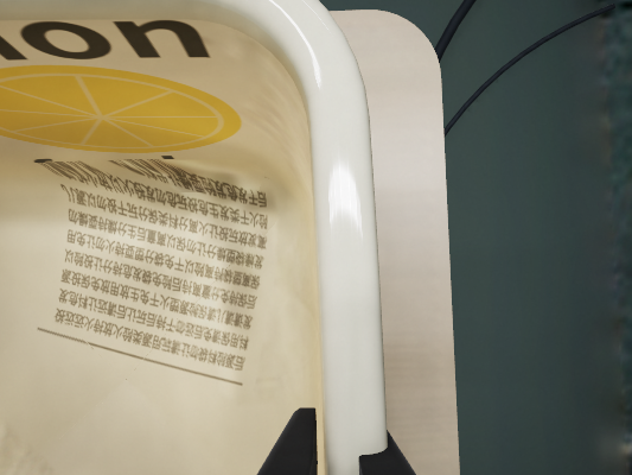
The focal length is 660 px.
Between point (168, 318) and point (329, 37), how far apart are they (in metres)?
0.160

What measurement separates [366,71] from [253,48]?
13.9 cm

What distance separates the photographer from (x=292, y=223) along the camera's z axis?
0.215 metres

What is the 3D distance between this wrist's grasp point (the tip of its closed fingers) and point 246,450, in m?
0.122

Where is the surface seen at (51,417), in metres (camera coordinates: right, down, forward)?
(-0.091, 0.062, 0.228)

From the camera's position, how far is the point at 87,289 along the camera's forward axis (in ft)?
0.751

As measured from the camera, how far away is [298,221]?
0.211 metres

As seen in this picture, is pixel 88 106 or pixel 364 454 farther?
pixel 88 106

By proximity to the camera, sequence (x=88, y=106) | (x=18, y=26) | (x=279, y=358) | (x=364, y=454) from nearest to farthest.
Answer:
(x=364, y=454)
(x=18, y=26)
(x=88, y=106)
(x=279, y=358)

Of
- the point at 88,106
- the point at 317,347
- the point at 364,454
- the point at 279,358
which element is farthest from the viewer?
the point at 279,358

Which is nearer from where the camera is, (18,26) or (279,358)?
(18,26)

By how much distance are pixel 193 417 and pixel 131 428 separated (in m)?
0.022

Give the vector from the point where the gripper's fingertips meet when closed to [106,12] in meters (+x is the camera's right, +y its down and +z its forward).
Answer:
(-0.034, -0.066, -0.010)

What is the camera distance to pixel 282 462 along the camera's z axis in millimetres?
84

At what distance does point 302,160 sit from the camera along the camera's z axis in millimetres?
157

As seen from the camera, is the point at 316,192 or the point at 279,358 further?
the point at 279,358

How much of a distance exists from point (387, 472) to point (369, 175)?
0.038 metres

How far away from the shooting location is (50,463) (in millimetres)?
225

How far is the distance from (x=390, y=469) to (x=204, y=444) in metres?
0.157

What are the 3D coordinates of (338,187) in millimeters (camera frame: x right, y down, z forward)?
(3, -7, 88)

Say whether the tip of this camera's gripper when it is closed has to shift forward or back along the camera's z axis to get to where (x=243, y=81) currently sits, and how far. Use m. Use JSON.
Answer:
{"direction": "forward", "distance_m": 0.022}

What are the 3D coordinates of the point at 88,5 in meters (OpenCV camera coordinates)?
(-0.033, -0.034, 0.096)

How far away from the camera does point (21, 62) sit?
0.402 ft

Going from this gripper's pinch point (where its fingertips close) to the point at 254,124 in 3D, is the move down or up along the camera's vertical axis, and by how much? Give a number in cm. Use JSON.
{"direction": "up", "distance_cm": 5.9}

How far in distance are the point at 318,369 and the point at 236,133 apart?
72mm

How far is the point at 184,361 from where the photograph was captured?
0.751 feet

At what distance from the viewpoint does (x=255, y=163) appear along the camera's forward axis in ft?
0.649
